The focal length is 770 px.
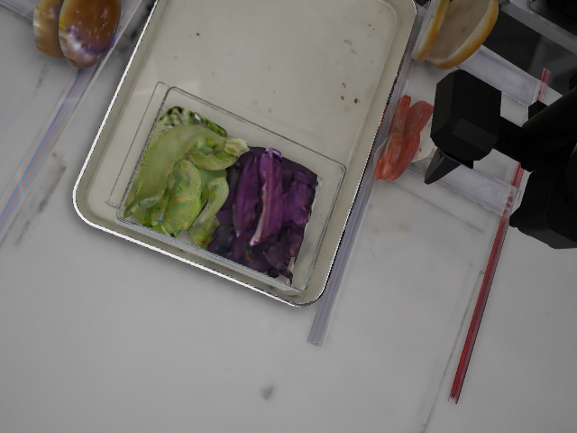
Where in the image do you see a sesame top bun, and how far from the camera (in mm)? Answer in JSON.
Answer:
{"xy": [95, 30], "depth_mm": 668}

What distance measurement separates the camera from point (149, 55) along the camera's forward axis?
0.747 metres

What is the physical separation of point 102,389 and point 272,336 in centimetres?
16.8

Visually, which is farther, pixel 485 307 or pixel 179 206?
pixel 485 307

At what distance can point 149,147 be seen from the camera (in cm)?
71.4

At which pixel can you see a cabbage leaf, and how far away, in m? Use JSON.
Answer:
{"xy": [271, 161], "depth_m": 0.742}

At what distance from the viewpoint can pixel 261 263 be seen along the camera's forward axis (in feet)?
2.430

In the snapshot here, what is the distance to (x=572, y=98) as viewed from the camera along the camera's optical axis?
0.526 m

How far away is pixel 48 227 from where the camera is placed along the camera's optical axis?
2.282 ft

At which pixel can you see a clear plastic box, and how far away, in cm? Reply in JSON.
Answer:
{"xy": [306, 261], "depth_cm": 73.3}

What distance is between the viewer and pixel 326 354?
76.4cm

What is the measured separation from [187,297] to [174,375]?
0.074m

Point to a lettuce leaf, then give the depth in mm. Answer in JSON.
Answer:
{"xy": [151, 178], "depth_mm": 703}

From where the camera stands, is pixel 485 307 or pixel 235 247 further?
pixel 485 307

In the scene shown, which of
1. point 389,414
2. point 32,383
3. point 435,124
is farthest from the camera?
point 389,414

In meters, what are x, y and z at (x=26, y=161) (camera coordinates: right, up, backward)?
(-0.238, 0.050, -0.697)

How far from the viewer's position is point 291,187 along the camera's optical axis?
2.462 feet

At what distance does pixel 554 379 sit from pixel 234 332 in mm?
369

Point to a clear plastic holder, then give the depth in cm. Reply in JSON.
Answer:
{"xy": [455, 181], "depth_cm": 83.6}

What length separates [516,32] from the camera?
6.002ft

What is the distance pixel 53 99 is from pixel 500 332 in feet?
1.708

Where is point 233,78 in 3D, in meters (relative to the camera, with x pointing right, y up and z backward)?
(-0.055, 0.139, -0.772)
